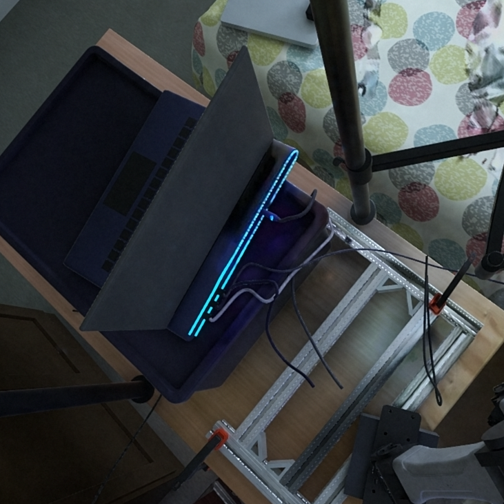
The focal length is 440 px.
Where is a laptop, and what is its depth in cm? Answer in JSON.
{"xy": [157, 211], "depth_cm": 47.9}
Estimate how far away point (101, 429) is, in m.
1.43
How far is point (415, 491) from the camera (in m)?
0.60
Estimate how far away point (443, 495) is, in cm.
54.8
